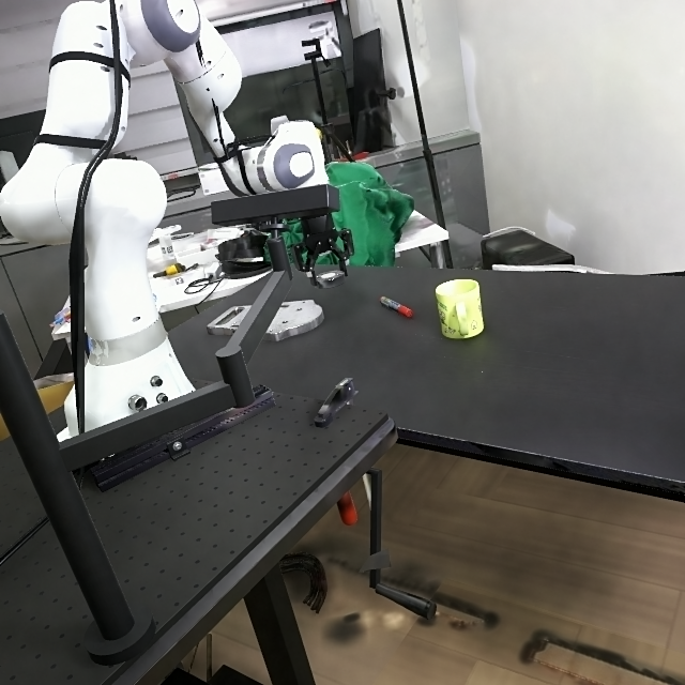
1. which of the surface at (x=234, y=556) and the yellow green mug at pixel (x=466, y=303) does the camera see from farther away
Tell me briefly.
The yellow green mug at pixel (x=466, y=303) is further away.
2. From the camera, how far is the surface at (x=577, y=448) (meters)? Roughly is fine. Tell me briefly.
Roughly 1.0 m.
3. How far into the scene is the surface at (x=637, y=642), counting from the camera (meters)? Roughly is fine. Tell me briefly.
I'd say 1.6 m.
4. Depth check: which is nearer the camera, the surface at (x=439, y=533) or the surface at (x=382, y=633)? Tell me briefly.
Pretty sure it's the surface at (x=382, y=633).
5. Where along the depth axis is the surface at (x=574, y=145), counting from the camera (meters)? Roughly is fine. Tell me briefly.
About 2.5 m.
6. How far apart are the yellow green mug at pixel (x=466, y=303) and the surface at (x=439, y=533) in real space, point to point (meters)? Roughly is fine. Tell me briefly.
Roughly 0.9 m.
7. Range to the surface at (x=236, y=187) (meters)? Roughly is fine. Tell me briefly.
Approximately 1.5 m.
